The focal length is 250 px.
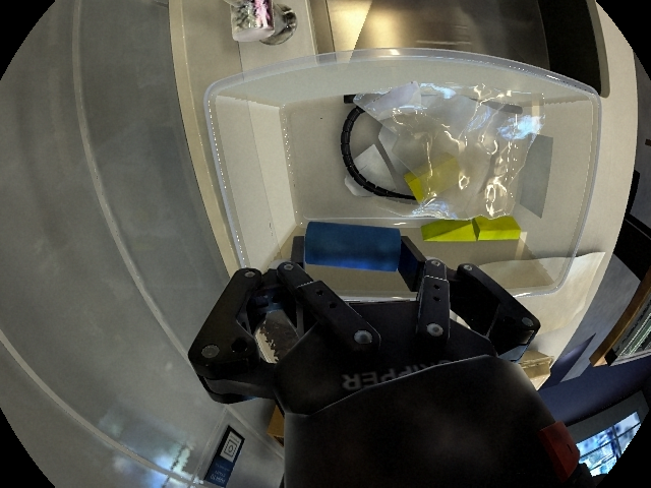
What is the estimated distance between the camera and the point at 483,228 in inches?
9.63

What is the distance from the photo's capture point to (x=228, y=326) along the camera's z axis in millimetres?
81

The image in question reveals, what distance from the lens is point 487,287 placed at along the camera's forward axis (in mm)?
104

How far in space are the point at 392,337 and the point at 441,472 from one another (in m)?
0.059

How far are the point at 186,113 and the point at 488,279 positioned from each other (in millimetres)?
256

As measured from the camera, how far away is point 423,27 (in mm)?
287

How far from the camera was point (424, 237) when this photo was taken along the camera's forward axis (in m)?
0.269

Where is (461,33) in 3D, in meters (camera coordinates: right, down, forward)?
(0.231, -0.359, 0.274)

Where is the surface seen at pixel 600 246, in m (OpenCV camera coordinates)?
(0.458, 0.004, 0.235)

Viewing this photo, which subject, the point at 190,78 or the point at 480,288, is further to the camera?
the point at 190,78

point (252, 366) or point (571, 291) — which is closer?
point (252, 366)

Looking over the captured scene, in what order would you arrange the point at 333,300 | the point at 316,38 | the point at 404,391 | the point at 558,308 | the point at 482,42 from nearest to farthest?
the point at 404,391 → the point at 333,300 → the point at 316,38 → the point at 482,42 → the point at 558,308

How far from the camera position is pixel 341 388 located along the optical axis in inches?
2.49

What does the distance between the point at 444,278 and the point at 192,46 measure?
0.877ft

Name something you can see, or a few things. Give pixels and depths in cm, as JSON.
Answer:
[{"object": "blue round block", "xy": [366, 254], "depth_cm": 14.9}, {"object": "plastic bag", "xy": [454, 165], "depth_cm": 21.0}, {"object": "black cord sleeve", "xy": [380, 190], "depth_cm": 27.0}, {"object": "yellow block", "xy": [457, 230], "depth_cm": 24.9}]

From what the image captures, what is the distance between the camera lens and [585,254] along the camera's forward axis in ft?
0.822

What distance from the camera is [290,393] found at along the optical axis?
6.2 cm

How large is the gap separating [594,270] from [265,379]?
20.45 inches
